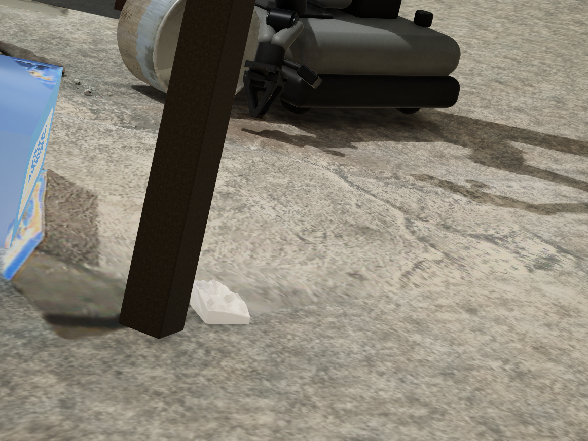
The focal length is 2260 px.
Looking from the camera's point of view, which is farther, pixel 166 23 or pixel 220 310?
pixel 166 23

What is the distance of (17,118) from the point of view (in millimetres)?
3445

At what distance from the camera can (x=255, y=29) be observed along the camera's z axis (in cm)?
458.7

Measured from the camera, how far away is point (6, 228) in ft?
11.192

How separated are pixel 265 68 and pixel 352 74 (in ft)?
1.044

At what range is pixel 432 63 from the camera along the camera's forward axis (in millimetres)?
4800

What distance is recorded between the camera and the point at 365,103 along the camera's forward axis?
15.404ft

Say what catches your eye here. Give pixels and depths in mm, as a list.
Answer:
- white chunk [222,302]: 3321 mm

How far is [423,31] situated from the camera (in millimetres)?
4848

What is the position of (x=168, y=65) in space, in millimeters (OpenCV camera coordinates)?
(-260, -322, 4691)

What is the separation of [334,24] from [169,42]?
34.4cm

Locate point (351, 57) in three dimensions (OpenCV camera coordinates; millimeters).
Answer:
(117, -334, 4625)

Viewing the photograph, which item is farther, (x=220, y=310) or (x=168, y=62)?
(x=168, y=62)

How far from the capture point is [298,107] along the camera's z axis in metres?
4.651

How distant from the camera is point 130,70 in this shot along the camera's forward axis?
4613 mm

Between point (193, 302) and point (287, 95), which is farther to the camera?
point (287, 95)

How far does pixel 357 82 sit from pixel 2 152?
141.8cm

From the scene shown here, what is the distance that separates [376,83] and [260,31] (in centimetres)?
35.9
